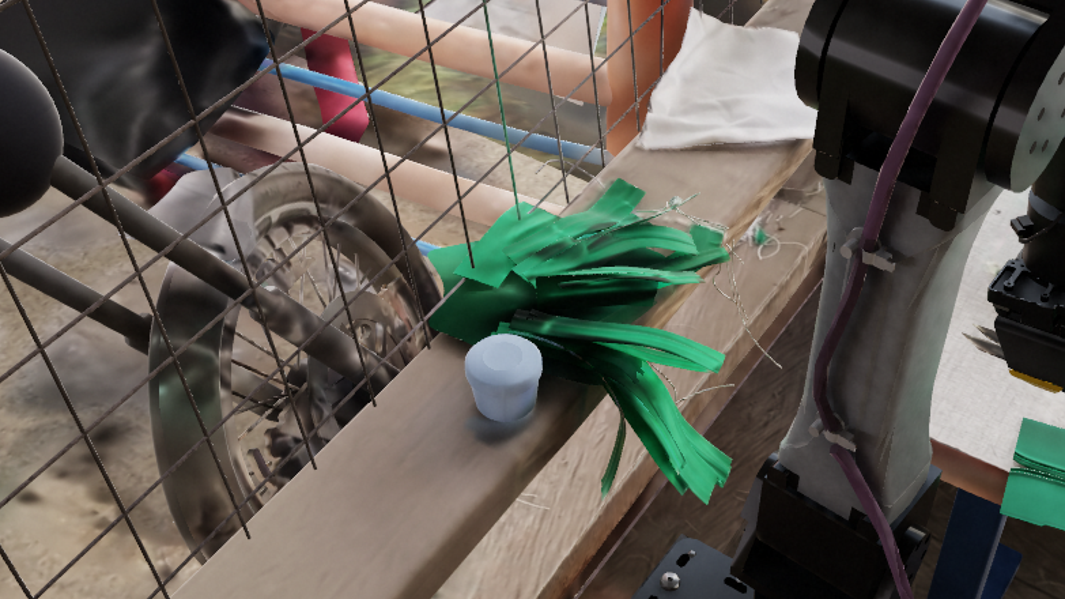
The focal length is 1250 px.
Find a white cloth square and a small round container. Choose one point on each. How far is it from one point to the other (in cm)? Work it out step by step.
White cloth square: at (718, 83), depth ≈ 102.6 cm
Small round container: at (520, 368), depth ≈ 75.2 cm
Gap in the image plane ≈ 25.5 cm
Depth gap = 102.6 − 75.2 = 27.4 cm
Total distance = √(gap in the image plane² + depth gap²) = √(25.5² + 27.4²) = 37.4 cm
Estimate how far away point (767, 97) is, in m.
1.020
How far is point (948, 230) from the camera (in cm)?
46.6
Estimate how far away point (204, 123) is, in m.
2.035
